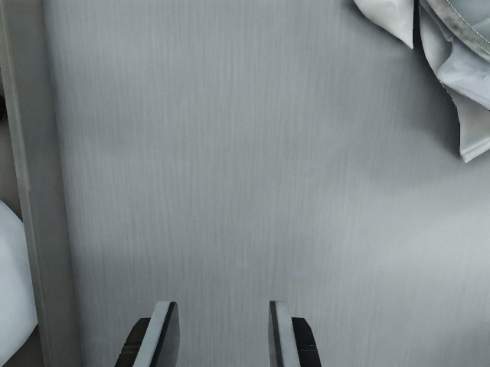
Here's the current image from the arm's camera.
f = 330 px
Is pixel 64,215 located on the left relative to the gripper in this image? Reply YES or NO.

YES

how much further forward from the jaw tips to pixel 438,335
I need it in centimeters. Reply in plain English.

For the fingertips to be even with pixel 438,335, the arm must advance 9.2 centimeters.

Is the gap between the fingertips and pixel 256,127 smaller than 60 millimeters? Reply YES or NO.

NO

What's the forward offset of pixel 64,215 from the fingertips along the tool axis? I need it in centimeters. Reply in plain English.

Ignoring sideways offset, pixel 64,215 is ahead of the fingertips along the tool axis by 11.1 centimeters.

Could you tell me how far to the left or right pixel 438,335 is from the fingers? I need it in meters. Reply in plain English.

The left/right displacement of pixel 438,335 relative to the tool tip is 0.148 meters to the right.

